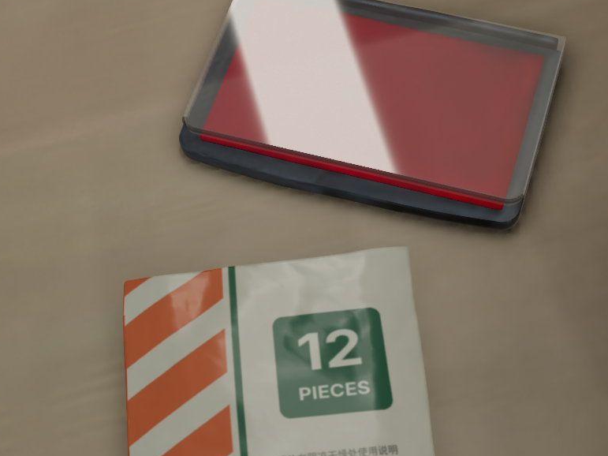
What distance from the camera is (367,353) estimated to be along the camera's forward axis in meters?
0.39

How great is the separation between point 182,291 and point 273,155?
0.09 meters

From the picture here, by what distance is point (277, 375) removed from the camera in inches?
15.23

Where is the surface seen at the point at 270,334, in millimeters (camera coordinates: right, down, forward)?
(-10, 31, 394)

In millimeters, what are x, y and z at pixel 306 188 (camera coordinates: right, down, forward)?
(1, -14, 478)

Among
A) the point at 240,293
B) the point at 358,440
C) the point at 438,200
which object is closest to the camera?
the point at 358,440

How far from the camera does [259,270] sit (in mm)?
405

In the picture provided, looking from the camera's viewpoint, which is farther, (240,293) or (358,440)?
(240,293)

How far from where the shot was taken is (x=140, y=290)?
0.40 metres

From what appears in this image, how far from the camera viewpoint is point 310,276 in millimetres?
403

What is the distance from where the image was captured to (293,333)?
0.39 metres

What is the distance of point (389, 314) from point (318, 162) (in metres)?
0.10

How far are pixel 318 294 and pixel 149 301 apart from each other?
0.165 ft

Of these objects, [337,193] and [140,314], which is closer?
[140,314]

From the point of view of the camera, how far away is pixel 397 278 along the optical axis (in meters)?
0.40

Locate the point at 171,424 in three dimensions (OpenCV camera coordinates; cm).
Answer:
(-3.7, 5.5, 38.1)

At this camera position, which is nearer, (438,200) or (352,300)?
(352,300)

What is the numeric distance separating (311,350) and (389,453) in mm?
38

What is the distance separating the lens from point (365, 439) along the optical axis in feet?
1.23

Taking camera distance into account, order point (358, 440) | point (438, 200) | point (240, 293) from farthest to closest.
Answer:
point (438, 200), point (240, 293), point (358, 440)

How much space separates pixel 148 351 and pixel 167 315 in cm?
1.2

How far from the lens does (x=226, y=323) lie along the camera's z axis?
1.299ft
